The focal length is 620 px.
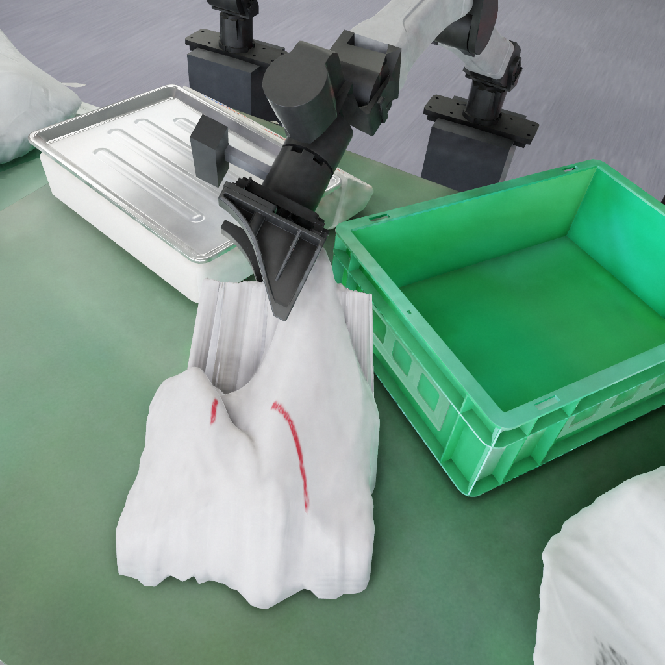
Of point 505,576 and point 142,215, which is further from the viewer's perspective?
point 142,215

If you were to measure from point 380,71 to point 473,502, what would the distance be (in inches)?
16.47

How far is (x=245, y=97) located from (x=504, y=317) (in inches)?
28.87

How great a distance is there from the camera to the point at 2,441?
0.588m

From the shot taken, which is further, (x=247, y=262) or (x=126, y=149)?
(x=126, y=149)

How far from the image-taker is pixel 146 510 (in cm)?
51.0

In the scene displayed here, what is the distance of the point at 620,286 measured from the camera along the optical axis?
0.818 meters

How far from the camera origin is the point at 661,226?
0.747 metres

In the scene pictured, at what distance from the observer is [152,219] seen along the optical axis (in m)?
0.703

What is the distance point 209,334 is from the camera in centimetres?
59.9

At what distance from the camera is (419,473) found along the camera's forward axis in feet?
1.978

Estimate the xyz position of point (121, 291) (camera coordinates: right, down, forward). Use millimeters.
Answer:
(-251, -48, 738)

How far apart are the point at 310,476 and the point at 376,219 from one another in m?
0.471

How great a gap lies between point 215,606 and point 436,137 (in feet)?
2.839

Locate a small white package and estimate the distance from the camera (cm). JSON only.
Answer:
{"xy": [304, 458], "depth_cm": 51.5}

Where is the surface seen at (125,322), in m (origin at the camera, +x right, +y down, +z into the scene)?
(-0.235, -0.011, 0.705)

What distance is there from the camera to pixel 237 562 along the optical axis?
496 mm

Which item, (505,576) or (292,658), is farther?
(505,576)
